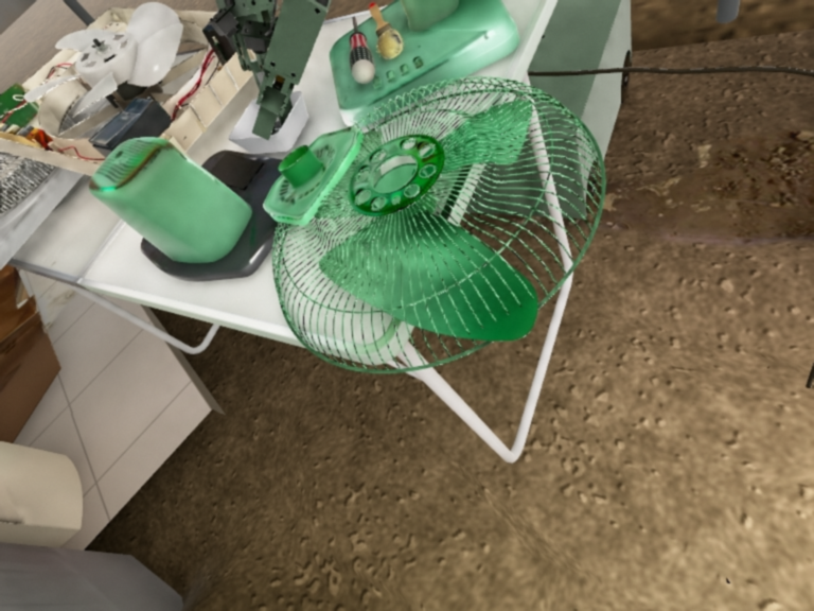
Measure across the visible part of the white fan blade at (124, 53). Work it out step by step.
Real size ≈ 28.2 cm
Opposite edges: (24, 94), (182, 30)
Apparent size = √((182 − 24)² + (94 − 30)²) = 170 px
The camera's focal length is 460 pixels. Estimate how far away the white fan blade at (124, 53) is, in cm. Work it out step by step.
Depth = focal length × real size ÷ apparent size = 460 × 28.2 ÷ 170 = 76.3 cm
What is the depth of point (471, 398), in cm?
111.8
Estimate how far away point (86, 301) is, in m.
1.952
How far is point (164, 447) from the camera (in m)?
1.356
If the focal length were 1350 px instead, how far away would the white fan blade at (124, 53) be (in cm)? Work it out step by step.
Depth = focal length × real size ÷ apparent size = 1350 × 28.2 ÷ 170 = 223.9 cm
